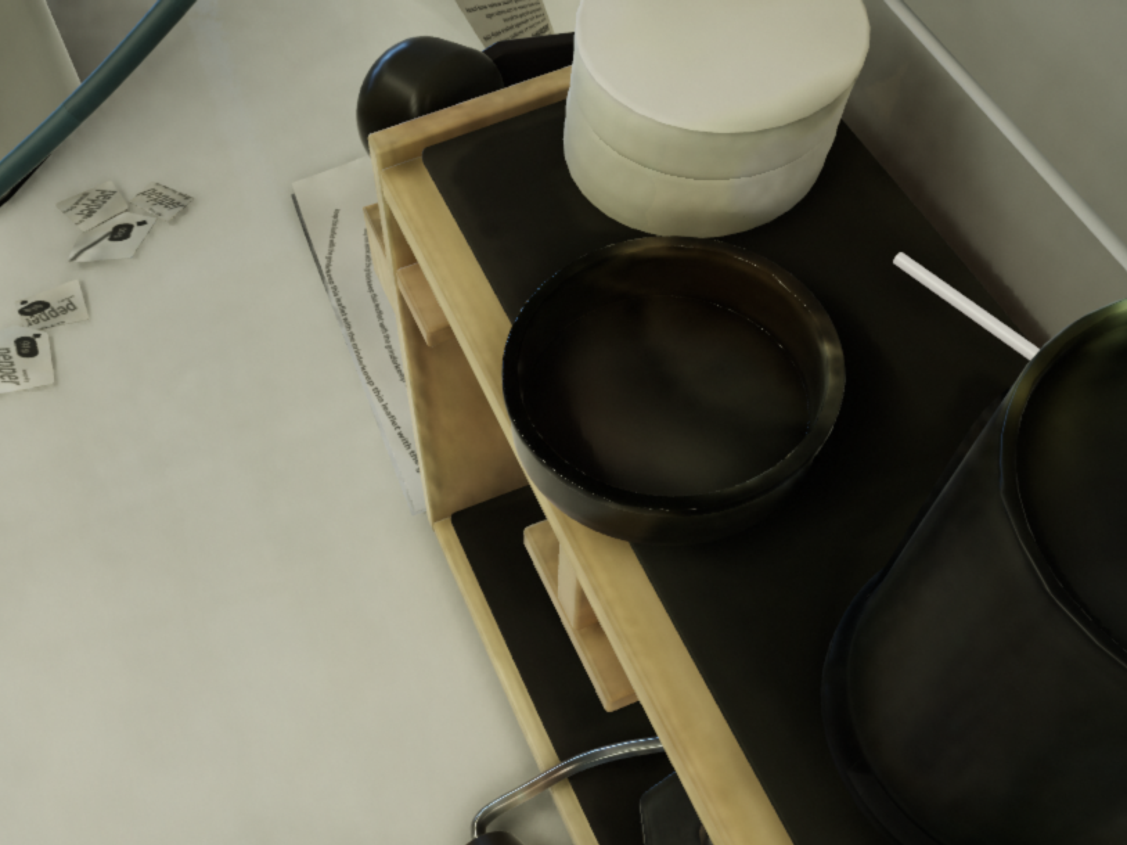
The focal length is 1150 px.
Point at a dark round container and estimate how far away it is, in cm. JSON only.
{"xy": [712, 344], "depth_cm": 26.0}
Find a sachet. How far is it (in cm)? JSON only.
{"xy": [107, 198], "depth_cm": 57.2}
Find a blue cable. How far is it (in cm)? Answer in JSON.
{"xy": [105, 81], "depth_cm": 35.3}
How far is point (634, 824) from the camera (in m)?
0.394
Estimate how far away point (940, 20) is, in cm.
28.7
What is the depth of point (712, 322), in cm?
26.3
